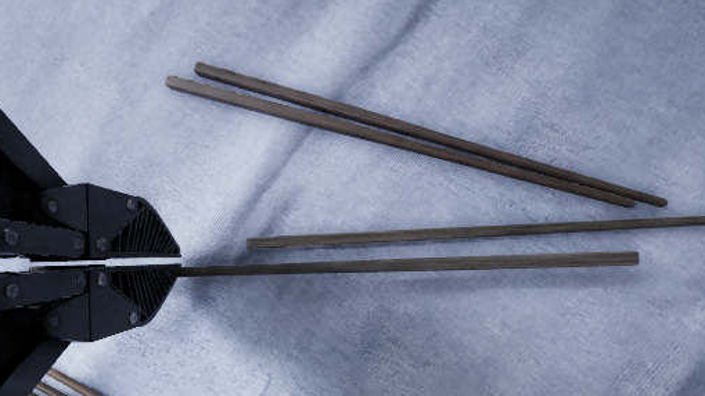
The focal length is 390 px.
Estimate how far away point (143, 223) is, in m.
0.160
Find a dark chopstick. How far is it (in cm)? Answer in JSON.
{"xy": [542, 262], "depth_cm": 16.6}
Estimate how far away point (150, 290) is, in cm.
16.5
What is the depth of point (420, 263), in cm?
17.2
